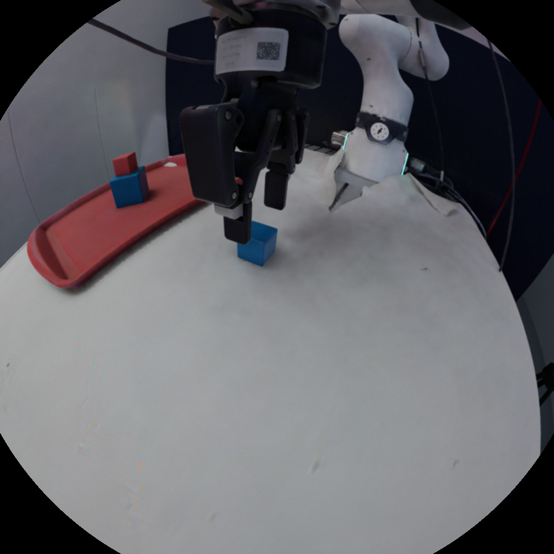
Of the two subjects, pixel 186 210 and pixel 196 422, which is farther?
pixel 186 210

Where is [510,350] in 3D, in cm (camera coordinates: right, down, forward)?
(29.0, 9.2, 14.8)

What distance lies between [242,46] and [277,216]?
217 mm

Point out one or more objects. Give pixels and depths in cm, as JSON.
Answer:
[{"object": "small red block", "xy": [125, 167], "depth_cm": 24.4}, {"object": "red tray", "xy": [91, 238], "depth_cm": 21.7}]

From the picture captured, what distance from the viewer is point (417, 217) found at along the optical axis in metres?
0.34

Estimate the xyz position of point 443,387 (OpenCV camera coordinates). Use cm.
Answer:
(13.9, 9.2, 12.9)

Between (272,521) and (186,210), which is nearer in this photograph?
(272,521)

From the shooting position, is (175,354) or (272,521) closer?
(272,521)

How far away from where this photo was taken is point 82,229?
9.16 inches

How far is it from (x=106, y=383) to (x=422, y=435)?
9.09 inches

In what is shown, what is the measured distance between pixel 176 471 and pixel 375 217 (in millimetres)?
383

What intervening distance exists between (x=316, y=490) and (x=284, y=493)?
0.02 meters

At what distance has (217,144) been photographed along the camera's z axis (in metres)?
0.09

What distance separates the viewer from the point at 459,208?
42.8 centimetres

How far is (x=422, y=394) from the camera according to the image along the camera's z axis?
12.7cm

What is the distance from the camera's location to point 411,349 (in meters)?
0.16

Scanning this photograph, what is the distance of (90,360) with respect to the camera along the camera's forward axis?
11.9 centimetres

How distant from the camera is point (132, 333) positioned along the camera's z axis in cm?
14.4
